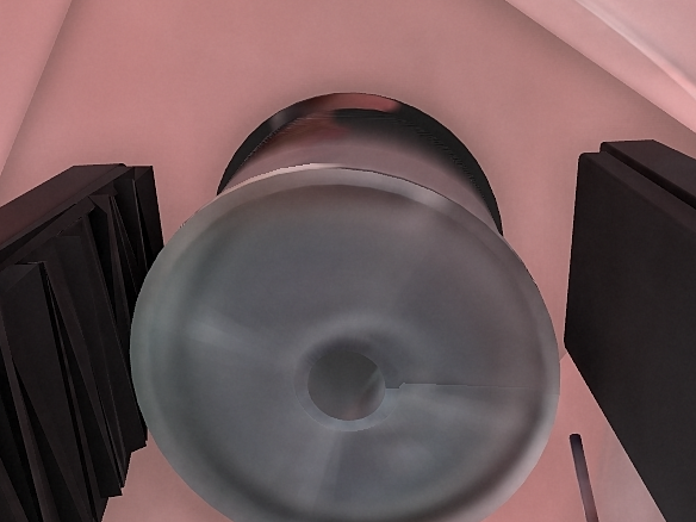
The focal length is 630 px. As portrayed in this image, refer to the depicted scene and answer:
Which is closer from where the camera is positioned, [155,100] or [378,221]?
[378,221]

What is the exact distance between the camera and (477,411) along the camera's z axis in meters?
0.072

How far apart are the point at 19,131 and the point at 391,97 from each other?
0.059 meters

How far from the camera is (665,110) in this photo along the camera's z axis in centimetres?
9.3

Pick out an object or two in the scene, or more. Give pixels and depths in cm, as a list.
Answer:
- thread spool (418, 381): 7.1 cm

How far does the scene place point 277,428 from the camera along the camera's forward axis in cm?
7.3

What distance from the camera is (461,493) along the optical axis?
76 millimetres

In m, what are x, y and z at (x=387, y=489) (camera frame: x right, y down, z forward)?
(0.005, 0.027, 0.076)

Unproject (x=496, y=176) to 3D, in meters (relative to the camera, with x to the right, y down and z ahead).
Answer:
(0.024, -0.014, 0.100)

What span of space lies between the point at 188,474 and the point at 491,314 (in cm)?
4.0

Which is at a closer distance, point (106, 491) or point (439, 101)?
point (106, 491)

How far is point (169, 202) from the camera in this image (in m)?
0.104

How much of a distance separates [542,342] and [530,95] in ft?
0.146

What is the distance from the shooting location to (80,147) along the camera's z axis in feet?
0.330

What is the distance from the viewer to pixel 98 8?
9.3cm

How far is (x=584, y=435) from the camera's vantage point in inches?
3.84

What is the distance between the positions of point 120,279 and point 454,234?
35 mm
